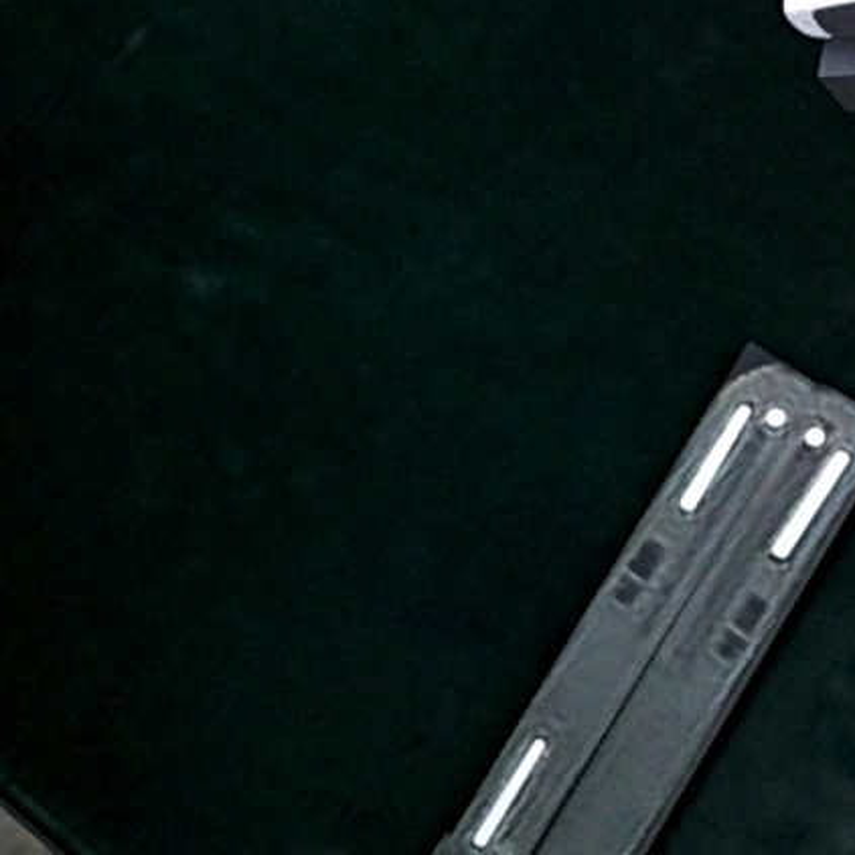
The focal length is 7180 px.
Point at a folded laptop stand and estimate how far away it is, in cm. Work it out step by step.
Position in the image: (754, 550)
Endpoints: (596, 596), (743, 687)
Size in pixels = √((743 - 596)² + (687 - 596)²) = 173 px
Real size ≈ 6.4 cm
Depth = focal length · real size / size in pixels = 7180 · 6.4 / 173 = 265.6 cm
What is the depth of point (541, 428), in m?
2.661
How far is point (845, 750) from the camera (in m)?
2.607
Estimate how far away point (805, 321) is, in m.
2.676
